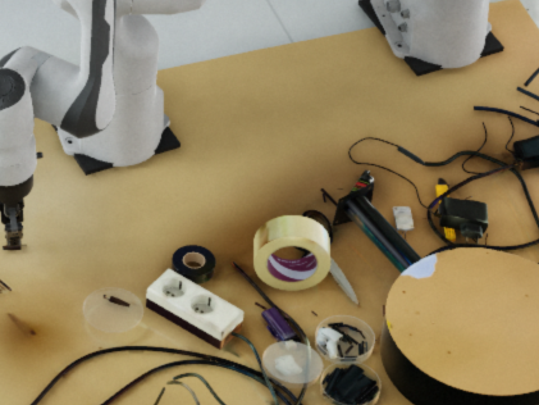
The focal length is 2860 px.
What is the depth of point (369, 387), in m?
4.282
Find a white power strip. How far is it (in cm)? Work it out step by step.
Position in the image: (205, 312)
Edges: (183, 328), (205, 289)
Size in the image = sqrt((205 - 183)^2 + (328 - 289)^2) = 45 px
Physical size: about 6.9 cm
Depth = focal length * physical size / size in the image = 2860 * 6.9 / 45 = 438.5 cm
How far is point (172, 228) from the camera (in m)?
4.513
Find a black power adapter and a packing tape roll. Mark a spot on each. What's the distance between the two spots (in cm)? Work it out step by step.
Black power adapter: pixel (533, 144), depth: about 466.2 cm
Packing tape roll: pixel (298, 227), depth: about 436.3 cm
Gap across the image: about 42.2 cm
Depth gap = 466.2 - 436.3 = 29.9 cm
Distance = sqrt(gap across the image^2 + depth gap^2) = sqrt(42.2^2 + 29.9^2) = 51.7 cm
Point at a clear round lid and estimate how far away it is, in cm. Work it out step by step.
Position in the image: (95, 304)
Edges: (81, 310), (143, 310)
Size in the image = 143 - 81 = 62 px
Physical size: about 9.4 cm
Depth = focal length * physical size / size in the image = 2860 * 9.4 / 62 = 433.6 cm
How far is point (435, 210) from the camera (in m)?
4.580
